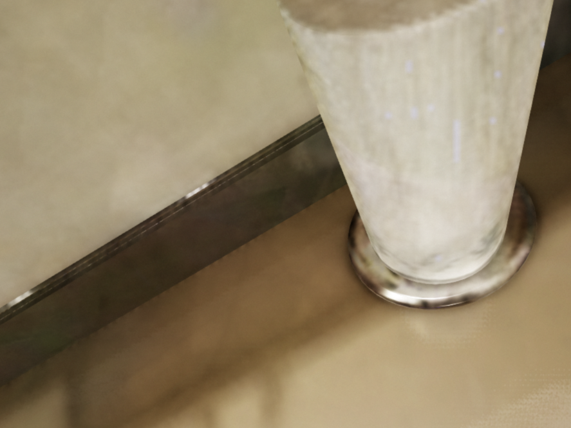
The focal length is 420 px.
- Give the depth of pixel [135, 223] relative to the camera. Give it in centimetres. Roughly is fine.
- 45 centimetres.
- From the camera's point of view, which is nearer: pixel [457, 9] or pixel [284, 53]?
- Pixel [457, 9].
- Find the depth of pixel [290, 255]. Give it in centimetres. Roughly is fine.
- 49 centimetres.
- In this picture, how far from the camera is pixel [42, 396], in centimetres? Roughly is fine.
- 52 centimetres.
